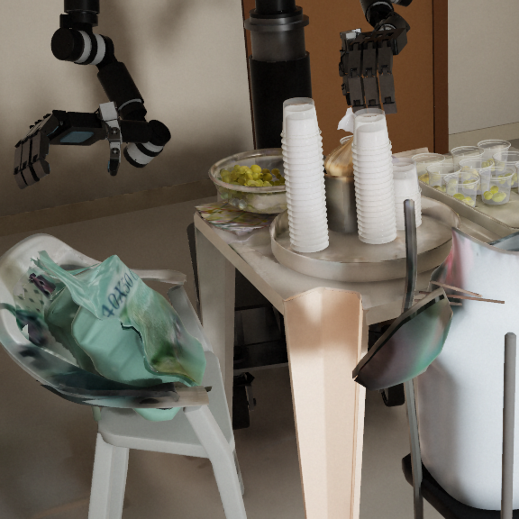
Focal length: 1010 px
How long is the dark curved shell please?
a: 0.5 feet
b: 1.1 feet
a
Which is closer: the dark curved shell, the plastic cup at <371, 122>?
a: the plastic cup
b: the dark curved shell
b
